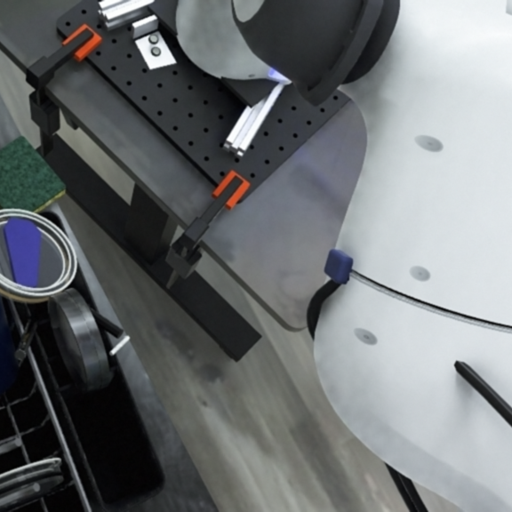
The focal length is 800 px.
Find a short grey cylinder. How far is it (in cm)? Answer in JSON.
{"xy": [71, 318], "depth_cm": 63.2}
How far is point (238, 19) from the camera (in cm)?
39.2
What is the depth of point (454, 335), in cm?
31.3
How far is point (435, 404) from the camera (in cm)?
32.1
